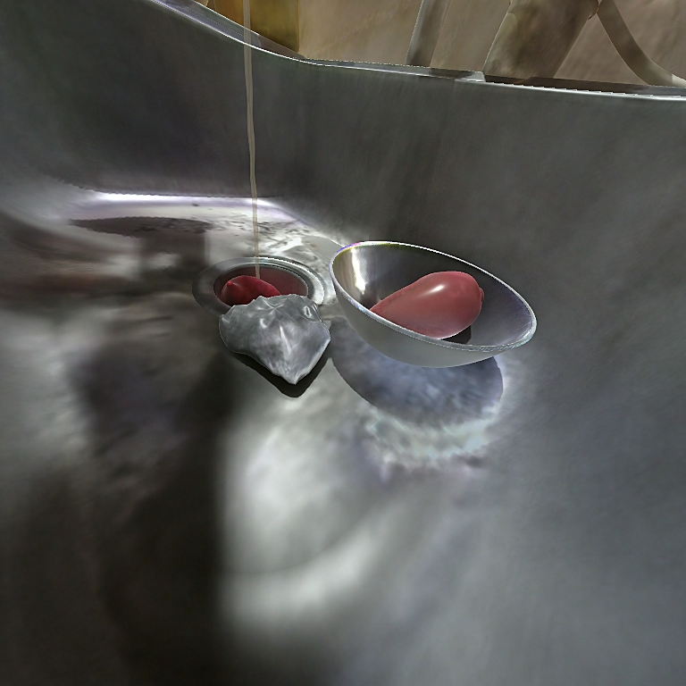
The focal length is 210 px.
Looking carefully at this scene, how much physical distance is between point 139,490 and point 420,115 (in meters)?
0.32

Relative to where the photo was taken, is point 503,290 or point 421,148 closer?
point 503,290

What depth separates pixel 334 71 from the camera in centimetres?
23.3

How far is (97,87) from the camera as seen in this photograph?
0.20 metres

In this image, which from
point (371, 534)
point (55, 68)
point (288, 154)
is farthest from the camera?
point (288, 154)

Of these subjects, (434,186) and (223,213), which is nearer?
(434,186)

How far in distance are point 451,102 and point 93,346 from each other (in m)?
0.31

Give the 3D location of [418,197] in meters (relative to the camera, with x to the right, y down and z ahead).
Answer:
(0.076, -0.147, 0.217)

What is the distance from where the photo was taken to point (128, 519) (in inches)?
2.83

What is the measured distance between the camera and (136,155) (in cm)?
23.6

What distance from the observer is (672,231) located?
108mm

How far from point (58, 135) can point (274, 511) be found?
0.37m

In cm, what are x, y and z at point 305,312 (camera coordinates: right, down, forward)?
(-2.6, -2.2, 15.0)

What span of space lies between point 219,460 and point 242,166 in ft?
1.23

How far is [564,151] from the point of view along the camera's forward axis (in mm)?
143

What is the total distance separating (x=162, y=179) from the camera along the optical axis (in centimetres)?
25.8

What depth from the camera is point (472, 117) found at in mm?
171

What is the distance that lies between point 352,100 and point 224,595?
380 mm

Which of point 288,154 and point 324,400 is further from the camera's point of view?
point 288,154

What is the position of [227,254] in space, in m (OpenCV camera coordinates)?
(-0.119, -0.091, 0.219)

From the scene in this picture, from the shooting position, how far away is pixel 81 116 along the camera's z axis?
201 millimetres

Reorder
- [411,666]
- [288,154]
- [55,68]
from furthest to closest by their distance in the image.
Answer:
[288,154] → [55,68] → [411,666]

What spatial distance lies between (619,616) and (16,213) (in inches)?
14.34
